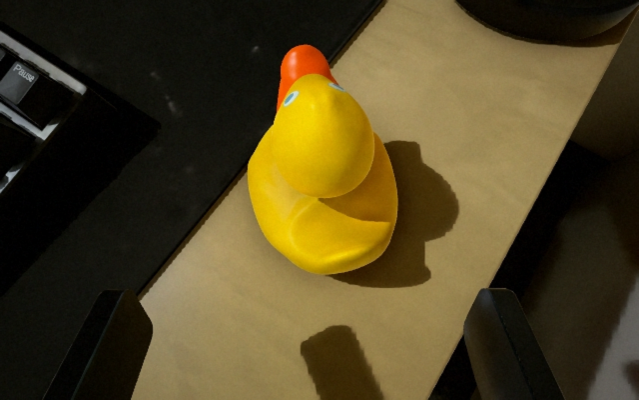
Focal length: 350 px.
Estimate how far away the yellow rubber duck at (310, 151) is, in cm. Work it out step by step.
Physical size ≈ 7.4 cm
Edges: (281, 64), (350, 270)
Apparent size = √((350 - 281)² + (270 - 64)²) = 217 px
Depth = focal length · physical size / apparent size = 350 · 7.4 / 217 = 11.9 cm
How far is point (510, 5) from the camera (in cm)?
17.3
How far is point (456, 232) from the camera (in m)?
0.16
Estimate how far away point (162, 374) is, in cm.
14.5
